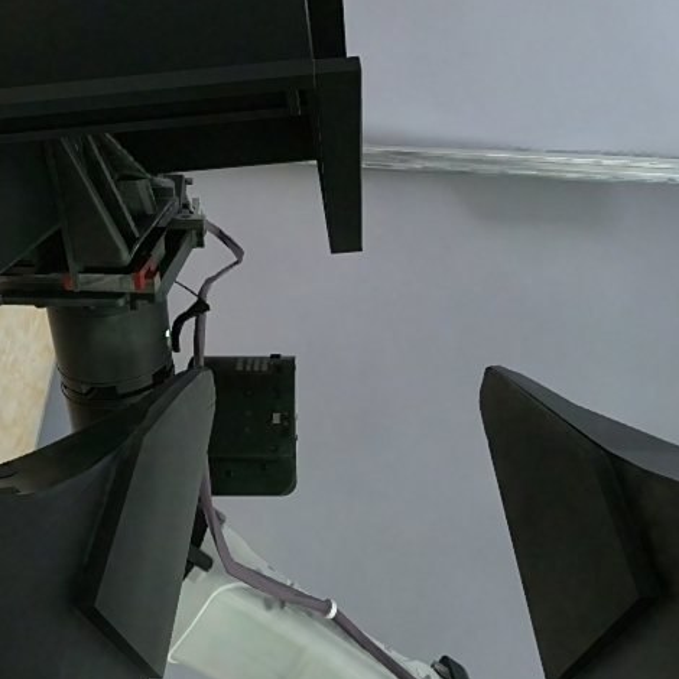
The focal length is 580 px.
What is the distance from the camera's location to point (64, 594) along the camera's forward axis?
0.242ft

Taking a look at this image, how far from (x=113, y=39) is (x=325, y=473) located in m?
0.682

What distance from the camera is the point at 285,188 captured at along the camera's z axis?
2.874 ft

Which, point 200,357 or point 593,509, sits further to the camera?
point 200,357

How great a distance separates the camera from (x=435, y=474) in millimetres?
763

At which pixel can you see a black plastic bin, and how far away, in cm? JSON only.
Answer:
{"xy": [124, 51], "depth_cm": 11.2}

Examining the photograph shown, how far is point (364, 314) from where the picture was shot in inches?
32.37

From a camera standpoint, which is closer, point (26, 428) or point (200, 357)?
point (200, 357)

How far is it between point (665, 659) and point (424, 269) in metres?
0.785

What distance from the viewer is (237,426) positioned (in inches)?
11.58

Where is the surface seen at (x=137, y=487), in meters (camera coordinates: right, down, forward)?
(-0.032, 0.023, 0.092)

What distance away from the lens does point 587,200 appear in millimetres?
902

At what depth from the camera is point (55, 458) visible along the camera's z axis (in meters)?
0.082

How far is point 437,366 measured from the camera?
0.806 metres

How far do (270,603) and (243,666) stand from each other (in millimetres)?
33

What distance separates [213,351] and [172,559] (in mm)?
688

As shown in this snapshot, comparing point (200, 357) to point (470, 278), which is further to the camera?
point (470, 278)

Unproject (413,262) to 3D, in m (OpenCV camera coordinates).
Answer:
(0.108, -0.114, 0.852)
